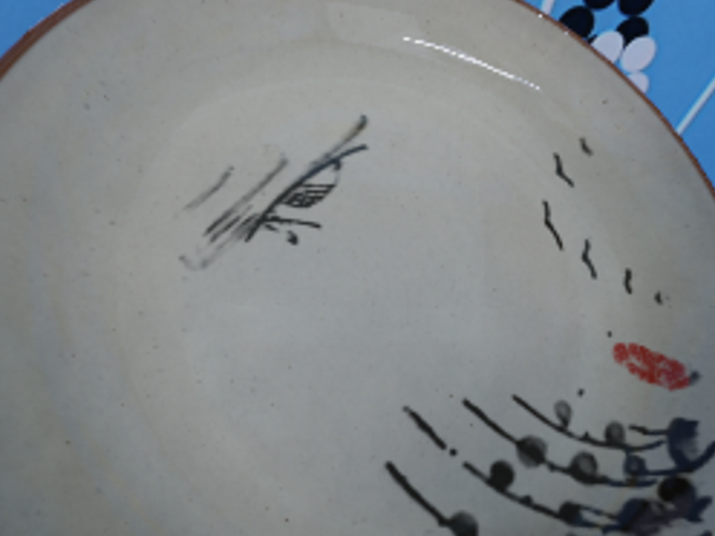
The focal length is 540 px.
nearest to cam (the beige plate @ (x=232, y=410)|the surface at (x=592, y=249)) ... the beige plate @ (x=232, y=410)
viewer distance to the surface at (x=393, y=476) ... 0.117 metres
camera depth of the surface at (x=456, y=234) ... 0.144 metres
camera-to-surface at (x=517, y=272) distance ... 0.144 metres
